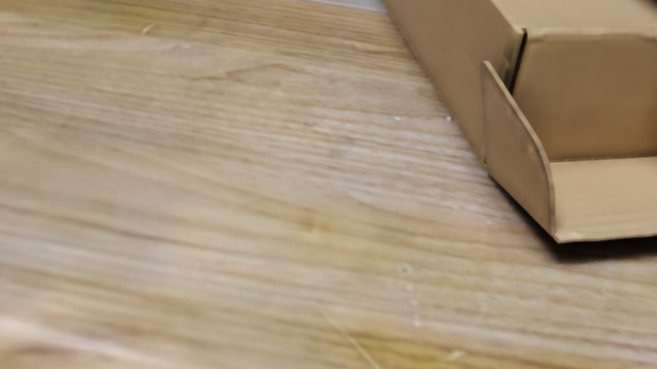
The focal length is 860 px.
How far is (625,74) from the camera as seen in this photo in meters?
0.320

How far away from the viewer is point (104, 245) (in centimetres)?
27.8

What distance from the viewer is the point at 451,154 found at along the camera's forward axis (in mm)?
341

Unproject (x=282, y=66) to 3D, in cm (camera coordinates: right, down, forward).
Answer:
(-2.0, -5.2, 37.7)

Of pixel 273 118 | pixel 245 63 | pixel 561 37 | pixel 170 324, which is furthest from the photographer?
pixel 245 63

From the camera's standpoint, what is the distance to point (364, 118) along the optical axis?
353 millimetres

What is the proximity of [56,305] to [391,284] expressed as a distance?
105 mm

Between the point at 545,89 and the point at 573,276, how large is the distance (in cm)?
7.0

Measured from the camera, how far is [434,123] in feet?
1.172

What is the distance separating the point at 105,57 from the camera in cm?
36.6

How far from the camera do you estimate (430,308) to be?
274 mm

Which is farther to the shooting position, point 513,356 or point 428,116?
point 428,116

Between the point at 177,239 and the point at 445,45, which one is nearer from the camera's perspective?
the point at 177,239

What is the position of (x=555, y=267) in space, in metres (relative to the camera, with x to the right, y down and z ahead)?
(0.079, 0.029, 0.296)

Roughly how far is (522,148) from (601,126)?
0.059 meters

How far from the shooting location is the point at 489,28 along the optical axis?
1.043ft

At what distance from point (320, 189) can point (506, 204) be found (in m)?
0.070

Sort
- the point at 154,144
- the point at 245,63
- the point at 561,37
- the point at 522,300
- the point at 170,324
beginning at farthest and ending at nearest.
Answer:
1. the point at 245,63
2. the point at 154,144
3. the point at 561,37
4. the point at 522,300
5. the point at 170,324

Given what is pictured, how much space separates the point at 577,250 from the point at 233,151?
0.432 ft

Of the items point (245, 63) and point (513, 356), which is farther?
point (245, 63)

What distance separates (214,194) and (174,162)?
0.076ft

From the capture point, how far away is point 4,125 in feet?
1.052

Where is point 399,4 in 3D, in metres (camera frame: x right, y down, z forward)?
(0.034, -0.086, 0.408)
